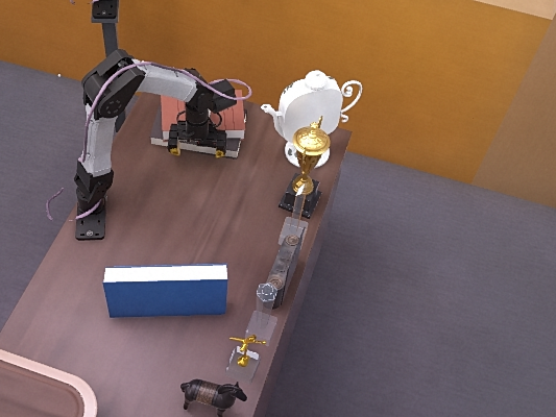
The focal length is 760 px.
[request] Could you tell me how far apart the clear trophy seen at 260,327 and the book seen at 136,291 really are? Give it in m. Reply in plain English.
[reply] I'd say 0.29 m.
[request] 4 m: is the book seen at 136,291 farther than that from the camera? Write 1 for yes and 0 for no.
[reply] 0
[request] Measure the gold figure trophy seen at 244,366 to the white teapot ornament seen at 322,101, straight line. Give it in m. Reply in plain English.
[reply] Somewhere around 0.68 m.
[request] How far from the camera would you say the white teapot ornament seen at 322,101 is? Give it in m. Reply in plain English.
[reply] 1.90 m or so.
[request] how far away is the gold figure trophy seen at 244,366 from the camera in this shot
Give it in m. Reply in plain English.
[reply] Around 1.67 m.
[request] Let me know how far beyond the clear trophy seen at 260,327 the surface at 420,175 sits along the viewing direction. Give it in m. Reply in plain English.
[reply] About 1.15 m further away.
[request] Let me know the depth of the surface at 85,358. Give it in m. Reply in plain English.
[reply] It's about 1.69 m away.
